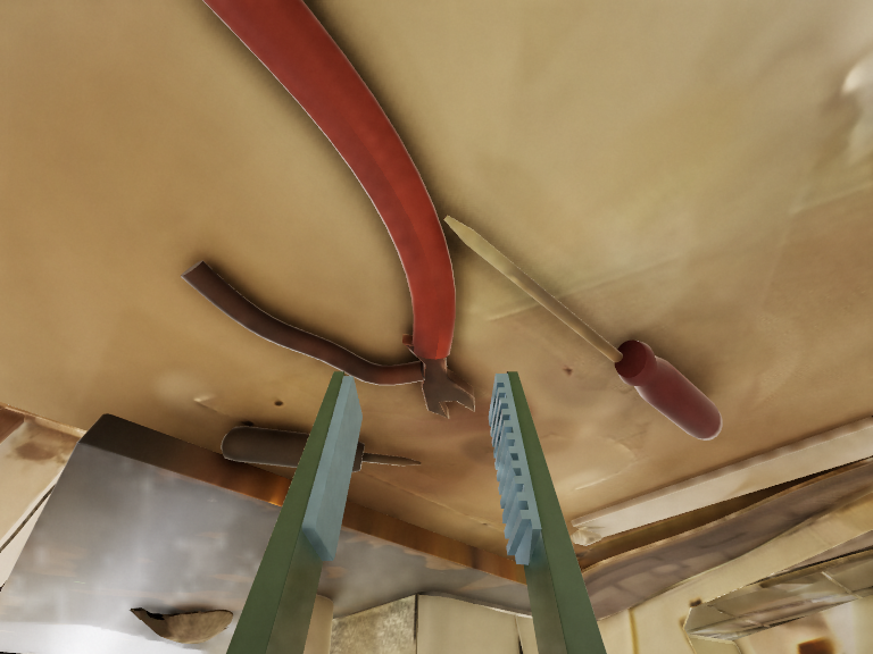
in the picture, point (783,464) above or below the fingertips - Below
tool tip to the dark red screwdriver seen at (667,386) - 12.8 cm
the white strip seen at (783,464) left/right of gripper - Right
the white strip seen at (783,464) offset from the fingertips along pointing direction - 5.1 cm
